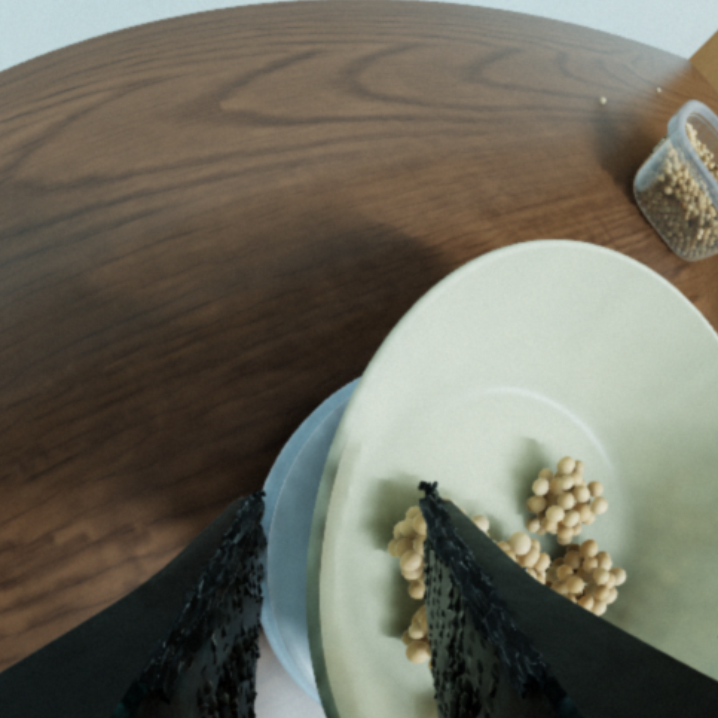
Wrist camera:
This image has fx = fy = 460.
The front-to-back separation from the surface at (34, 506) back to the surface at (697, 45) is 39.1 cm.
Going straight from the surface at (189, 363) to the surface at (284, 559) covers 8.7 cm.
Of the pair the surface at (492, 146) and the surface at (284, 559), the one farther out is the surface at (492, 146).
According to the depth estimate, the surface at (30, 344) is 15.6 cm from the camera.
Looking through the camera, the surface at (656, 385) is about 14.6 cm away.
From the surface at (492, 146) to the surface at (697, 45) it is 73.2 cm.
